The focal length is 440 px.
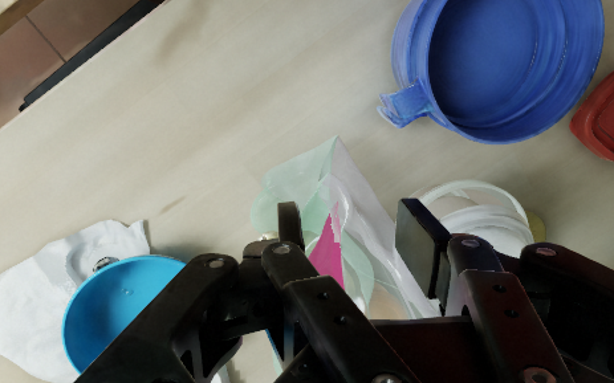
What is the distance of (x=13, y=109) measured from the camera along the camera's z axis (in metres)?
1.099

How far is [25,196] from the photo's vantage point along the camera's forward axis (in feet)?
1.023

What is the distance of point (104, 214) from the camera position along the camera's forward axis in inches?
12.84

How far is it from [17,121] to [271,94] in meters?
0.180

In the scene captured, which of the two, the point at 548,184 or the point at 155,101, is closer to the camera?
the point at 155,101

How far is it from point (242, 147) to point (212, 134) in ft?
0.078

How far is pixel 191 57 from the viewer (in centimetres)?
30.2

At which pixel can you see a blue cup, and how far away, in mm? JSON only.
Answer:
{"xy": [528, 48], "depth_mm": 311}

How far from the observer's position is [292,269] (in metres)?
0.112

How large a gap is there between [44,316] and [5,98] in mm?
1007

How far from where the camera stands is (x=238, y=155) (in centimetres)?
33.0

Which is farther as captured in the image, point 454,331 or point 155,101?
point 155,101

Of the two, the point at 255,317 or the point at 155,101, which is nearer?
the point at 255,317

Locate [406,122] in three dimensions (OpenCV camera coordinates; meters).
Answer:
(0.067, -0.047, 0.303)

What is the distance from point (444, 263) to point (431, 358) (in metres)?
0.050

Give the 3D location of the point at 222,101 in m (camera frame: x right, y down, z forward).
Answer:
(-0.062, -0.066, 0.315)

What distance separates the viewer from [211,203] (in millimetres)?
338

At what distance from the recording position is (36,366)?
34.0 centimetres
